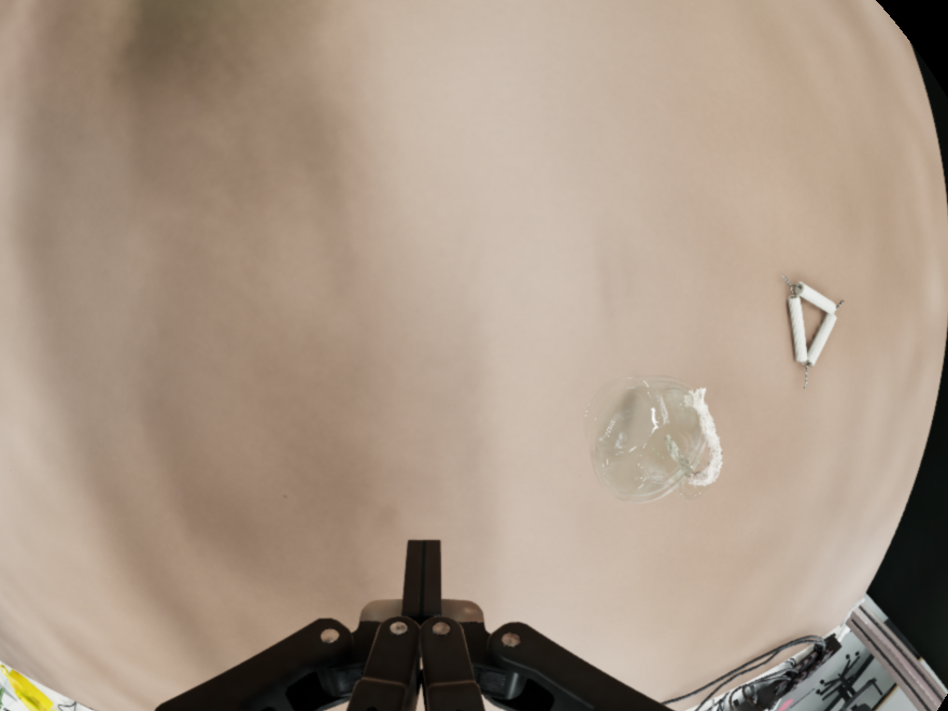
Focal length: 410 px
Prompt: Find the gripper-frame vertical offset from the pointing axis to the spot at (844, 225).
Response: up by 18.6cm

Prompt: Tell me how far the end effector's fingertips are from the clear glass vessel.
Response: 12.5cm

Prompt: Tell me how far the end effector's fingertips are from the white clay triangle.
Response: 35.0cm

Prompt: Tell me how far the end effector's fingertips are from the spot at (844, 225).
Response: 42.7cm

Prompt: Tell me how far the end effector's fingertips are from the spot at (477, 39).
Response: 28.0cm

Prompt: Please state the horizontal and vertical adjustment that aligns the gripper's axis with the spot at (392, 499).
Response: left by 2.6cm; down by 4.3cm

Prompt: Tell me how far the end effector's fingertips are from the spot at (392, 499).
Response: 12.8cm

